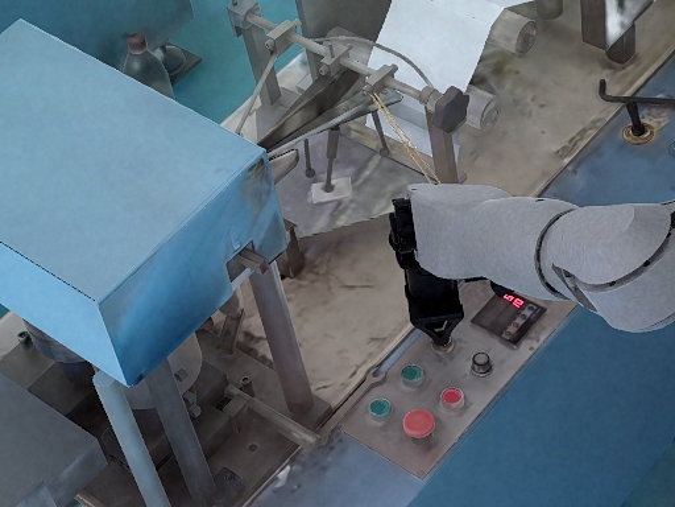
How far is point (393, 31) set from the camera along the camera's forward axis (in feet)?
7.58

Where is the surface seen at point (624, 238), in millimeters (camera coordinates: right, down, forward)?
(269, -14, 1495)

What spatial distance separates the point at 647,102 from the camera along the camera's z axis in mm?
2341

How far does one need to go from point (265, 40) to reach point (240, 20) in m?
0.06

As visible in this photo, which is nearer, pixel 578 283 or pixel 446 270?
pixel 578 283

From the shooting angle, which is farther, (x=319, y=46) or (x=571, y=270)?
(x=319, y=46)

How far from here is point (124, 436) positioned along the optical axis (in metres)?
1.77

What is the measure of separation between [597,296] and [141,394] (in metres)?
0.64

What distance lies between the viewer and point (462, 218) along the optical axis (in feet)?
5.79

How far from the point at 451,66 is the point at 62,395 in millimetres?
709

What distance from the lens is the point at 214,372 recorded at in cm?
204.4

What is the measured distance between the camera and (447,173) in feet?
7.07

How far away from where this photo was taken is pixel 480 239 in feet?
5.63

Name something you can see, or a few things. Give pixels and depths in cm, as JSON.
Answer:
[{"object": "red stop button", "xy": [421, 425], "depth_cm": 198.5}, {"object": "dark grey hex key", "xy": [601, 83], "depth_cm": 237.5}]

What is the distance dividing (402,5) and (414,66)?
0.15 m

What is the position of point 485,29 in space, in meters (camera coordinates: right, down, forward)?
(0.207, -0.312, 2.224)

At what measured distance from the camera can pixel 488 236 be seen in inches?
66.96

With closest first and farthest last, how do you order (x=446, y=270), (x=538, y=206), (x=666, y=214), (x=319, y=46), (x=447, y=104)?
1. (x=666, y=214)
2. (x=538, y=206)
3. (x=446, y=270)
4. (x=447, y=104)
5. (x=319, y=46)
